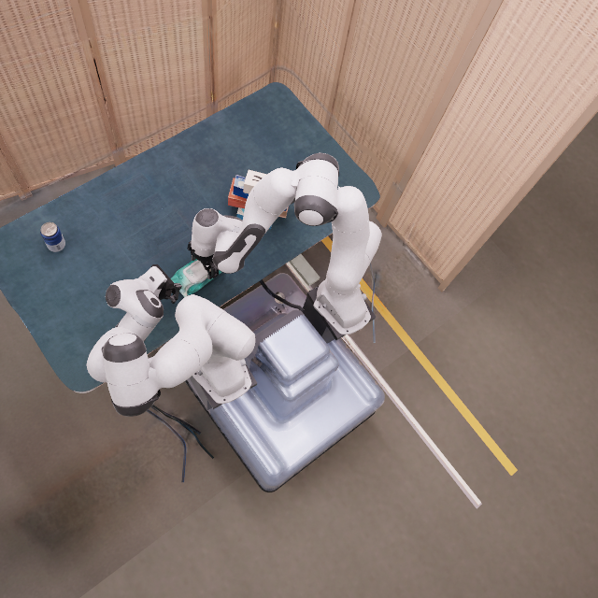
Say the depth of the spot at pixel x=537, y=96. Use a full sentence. The spot at pixel x=537, y=96 appears at a camera distance of 2.08 m.
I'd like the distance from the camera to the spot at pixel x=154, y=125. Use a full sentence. From the lens, the spot at pixel x=154, y=125 is about 3.06 m away.
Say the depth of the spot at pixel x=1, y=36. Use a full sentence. The estimated depth of the spot at pixel x=1, y=36 from the camera is 2.28 m.
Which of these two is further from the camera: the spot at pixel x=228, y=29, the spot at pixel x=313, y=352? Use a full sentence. Between the spot at pixel x=313, y=352 and the spot at pixel x=228, y=29, the one that lies farther from the camera is the spot at pixel x=228, y=29.
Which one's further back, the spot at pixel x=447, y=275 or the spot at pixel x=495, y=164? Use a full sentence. Measured from the camera, the farther of the spot at pixel x=447, y=275 and the spot at pixel x=495, y=164 is the spot at pixel x=447, y=275.
